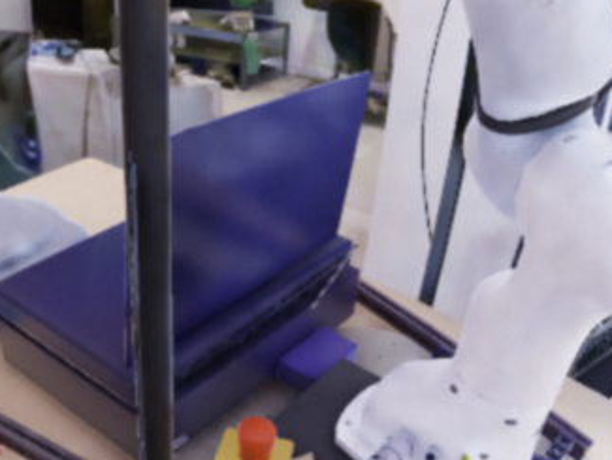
If you stretched a string from pixel (272, 119) straight to pixel (456, 332), how long would it be (centimeters)? Roughly is fine. Spell it out. Answer: Fifty centimetres
If you stretched a string from pixel (19, 244) straight to pixel (149, 29), how long would it be (centimeters)? Roughly is fine. Spell it out. Answer: Sixty-nine centimetres
If you stretched a string from pixel (16, 349) straight to pixel (102, 342), how long would it be (centimeters)? Roughly is fine. Spell it out. Answer: Eighteen centimetres
Given pixel (272, 119) and pixel (19, 244), return the one closer to the camera. Answer: Pixel (272, 119)
nearer the camera? pixel (456, 332) or pixel (16, 349) Answer: Pixel (16, 349)
how about pixel (144, 261), is it farther than 20 centimetres from the camera Answer: Yep
Which is the more faraway one, pixel (102, 342) or pixel (149, 29)? Answer: Pixel (102, 342)
